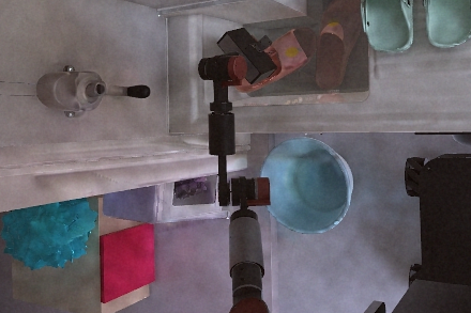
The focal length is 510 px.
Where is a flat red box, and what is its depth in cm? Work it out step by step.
Pixel: (133, 267)
Edge pixels: (126, 228), (127, 292)
Span in the image = √((127 - 126)² + (292 - 228)²) = 64 px
Real span ≈ 30.1 cm
Depth = focal length × real span / span in the image = 510 × 30.1 / 64 = 239.9 cm
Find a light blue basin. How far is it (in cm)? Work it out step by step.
Pixel: (294, 194)
Edge pixels: (262, 164), (348, 207)
Span in the image = √((348 - 262)² + (207 - 164)²) = 96 px
Real span ≈ 38.6 cm
Depth = focal length × real span / span in the image = 510 × 38.6 / 96 = 205.1 cm
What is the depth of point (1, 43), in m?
0.962
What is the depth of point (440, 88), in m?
1.051
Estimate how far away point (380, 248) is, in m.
2.067
